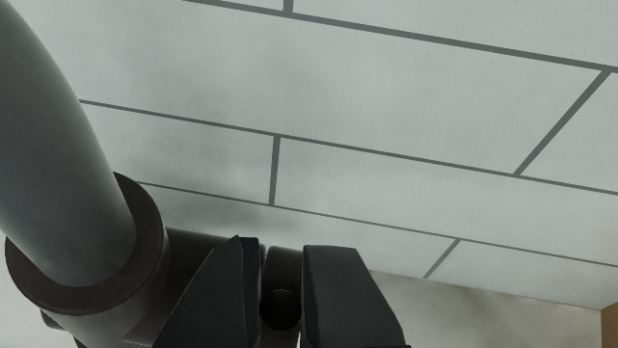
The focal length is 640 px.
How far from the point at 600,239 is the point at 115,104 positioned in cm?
11.6

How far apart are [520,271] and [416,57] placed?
0.099 meters

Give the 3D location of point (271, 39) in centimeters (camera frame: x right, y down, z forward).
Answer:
(-0.6, -2.2, 10.6)

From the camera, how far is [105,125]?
14.1cm

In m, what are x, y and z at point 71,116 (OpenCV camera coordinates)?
(-0.031, -0.008, 0.084)

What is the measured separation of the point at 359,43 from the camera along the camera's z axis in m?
0.104

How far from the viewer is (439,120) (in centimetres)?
12.0

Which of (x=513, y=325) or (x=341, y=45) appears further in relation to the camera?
(x=513, y=325)

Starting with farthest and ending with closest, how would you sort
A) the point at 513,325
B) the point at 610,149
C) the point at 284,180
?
the point at 513,325 > the point at 284,180 > the point at 610,149

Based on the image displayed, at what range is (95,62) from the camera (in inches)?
4.69

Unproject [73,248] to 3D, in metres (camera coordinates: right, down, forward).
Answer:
(-0.040, 0.012, 0.105)

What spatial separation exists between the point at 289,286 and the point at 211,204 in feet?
0.138

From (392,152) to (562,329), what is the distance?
10.2 centimetres

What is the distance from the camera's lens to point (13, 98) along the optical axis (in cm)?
6.9

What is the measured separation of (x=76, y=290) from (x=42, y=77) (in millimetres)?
61

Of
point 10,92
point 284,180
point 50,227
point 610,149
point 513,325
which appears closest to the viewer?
point 10,92

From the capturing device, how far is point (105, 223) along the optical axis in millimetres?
107

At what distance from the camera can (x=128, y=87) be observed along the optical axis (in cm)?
12.5

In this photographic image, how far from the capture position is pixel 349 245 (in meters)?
0.184

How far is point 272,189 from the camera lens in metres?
0.157

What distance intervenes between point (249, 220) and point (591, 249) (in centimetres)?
8.8

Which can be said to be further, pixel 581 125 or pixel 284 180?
pixel 284 180
